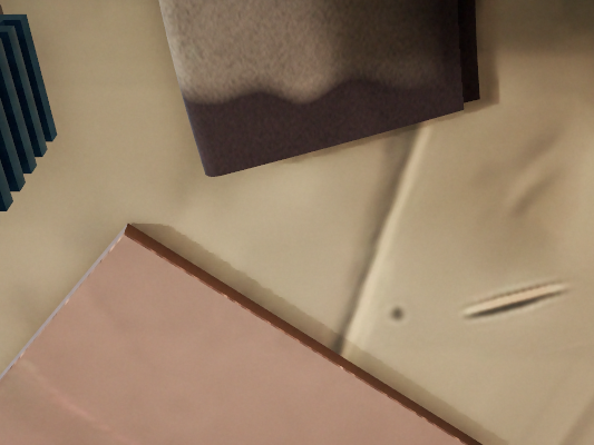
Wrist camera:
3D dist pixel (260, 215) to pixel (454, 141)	38 millimeters
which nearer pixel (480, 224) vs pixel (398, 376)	pixel (480, 224)
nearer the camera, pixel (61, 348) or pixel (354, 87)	pixel (354, 87)
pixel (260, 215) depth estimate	130 millimeters
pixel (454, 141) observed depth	120 millimeters
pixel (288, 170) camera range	125 millimeters
